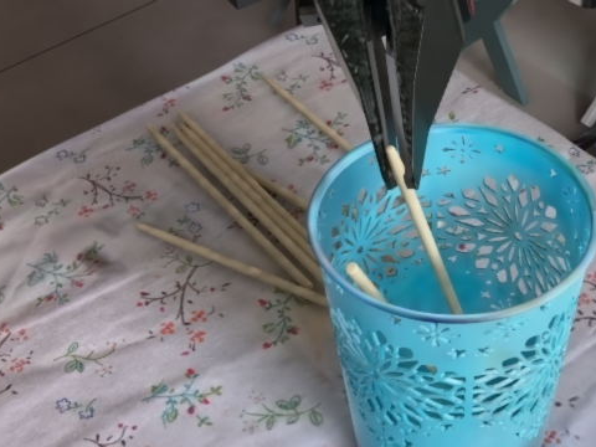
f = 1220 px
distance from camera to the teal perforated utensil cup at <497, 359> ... 53.4 centimetres
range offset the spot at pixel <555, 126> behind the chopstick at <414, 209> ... 69.5 centimetres
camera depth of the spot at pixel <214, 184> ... 80.9 centimetres
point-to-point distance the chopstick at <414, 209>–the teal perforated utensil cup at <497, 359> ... 7.5 centimetres
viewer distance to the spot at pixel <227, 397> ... 68.3 centimetres
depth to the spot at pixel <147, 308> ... 73.5 centimetres
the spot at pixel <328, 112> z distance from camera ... 85.2 centimetres
